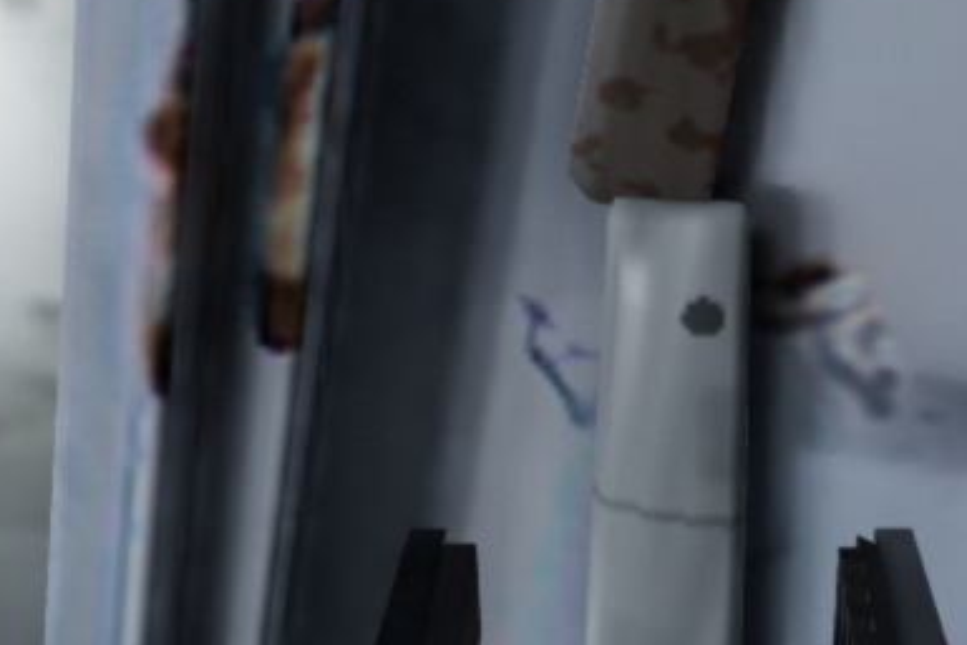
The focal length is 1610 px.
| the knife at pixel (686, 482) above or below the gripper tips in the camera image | above |
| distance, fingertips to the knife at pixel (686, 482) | 4 cm |
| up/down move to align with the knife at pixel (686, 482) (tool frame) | down by 1 cm |
